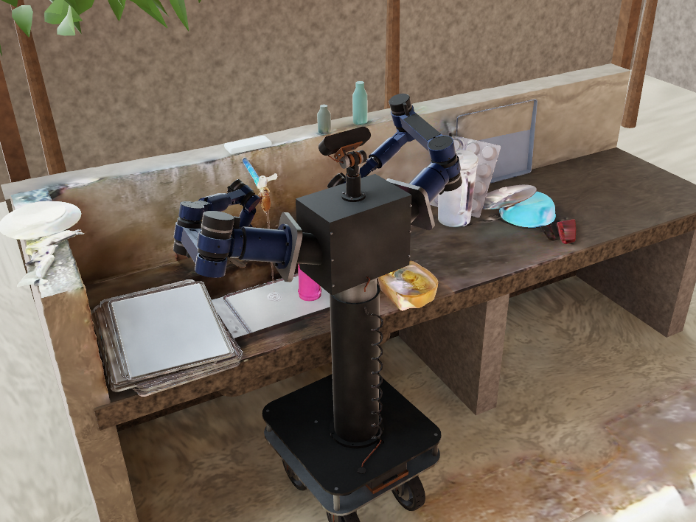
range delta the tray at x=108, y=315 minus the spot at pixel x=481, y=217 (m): -0.7
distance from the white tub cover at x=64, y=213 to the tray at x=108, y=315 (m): 0.4
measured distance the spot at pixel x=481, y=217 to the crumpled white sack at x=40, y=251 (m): 1.8
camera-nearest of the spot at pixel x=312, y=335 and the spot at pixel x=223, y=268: spot at pixel x=223, y=268
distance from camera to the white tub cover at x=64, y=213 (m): 2.4
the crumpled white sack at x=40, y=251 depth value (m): 2.2
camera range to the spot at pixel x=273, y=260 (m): 2.1
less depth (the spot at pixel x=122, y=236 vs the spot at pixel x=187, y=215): spot at pixel x=187, y=215
